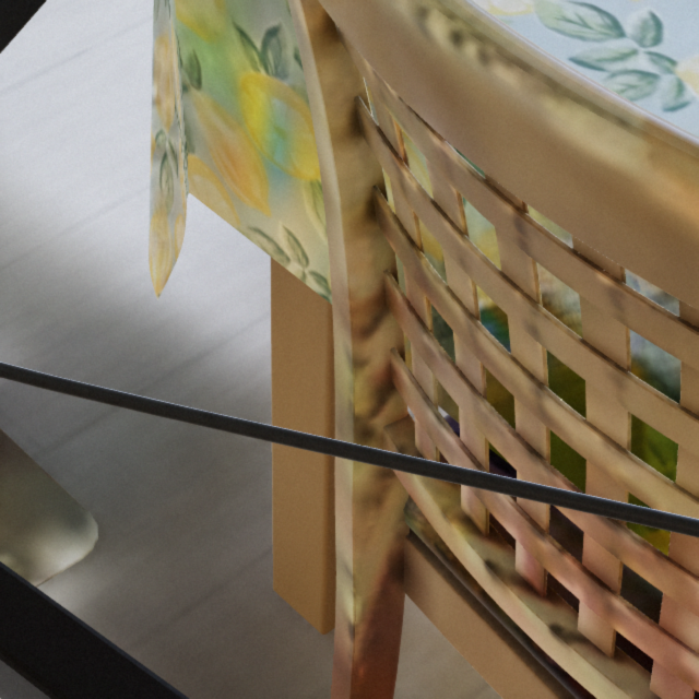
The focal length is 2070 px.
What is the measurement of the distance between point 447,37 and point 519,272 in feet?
0.60

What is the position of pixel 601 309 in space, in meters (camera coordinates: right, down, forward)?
(0.109, -0.017, 0.896)

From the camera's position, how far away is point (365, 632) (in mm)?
1378

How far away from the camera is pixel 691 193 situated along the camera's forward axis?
0.73 m

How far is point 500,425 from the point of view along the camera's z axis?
3.531 ft

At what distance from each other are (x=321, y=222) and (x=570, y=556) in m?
0.33

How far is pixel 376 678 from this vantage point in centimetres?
141.8

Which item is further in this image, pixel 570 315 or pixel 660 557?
pixel 570 315

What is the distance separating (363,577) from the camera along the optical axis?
1.34m

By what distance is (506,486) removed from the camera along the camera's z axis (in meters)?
0.44

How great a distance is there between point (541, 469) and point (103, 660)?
612 millimetres

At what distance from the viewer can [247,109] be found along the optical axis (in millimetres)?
1326

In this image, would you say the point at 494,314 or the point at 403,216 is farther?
the point at 494,314

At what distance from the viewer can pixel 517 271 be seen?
954 millimetres

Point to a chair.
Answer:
[455, 84]

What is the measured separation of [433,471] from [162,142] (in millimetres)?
1007

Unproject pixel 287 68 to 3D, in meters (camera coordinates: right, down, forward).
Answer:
(-0.038, -0.172, 1.263)

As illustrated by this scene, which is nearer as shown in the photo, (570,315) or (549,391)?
(549,391)
